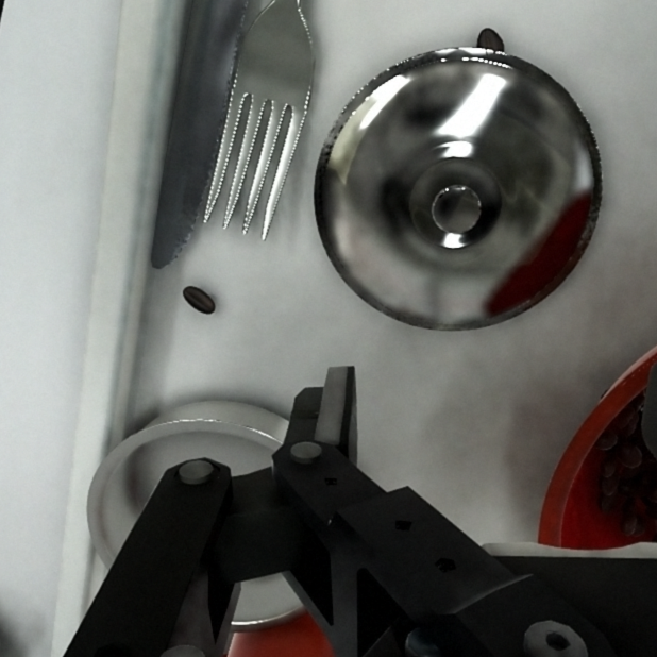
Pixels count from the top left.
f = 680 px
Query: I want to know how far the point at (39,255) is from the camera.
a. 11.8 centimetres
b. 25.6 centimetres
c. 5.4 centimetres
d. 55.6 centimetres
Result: b
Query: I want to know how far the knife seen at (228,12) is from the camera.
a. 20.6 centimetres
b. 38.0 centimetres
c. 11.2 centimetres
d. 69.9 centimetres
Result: a
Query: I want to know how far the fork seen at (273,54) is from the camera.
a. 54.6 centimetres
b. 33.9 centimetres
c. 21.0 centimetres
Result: c
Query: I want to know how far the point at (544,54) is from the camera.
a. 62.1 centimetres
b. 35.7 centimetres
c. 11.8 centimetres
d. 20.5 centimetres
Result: d
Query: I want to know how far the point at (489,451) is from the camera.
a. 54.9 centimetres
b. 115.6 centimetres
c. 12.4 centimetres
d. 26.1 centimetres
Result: d
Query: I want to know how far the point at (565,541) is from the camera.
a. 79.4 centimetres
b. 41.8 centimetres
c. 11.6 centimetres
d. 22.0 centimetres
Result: d
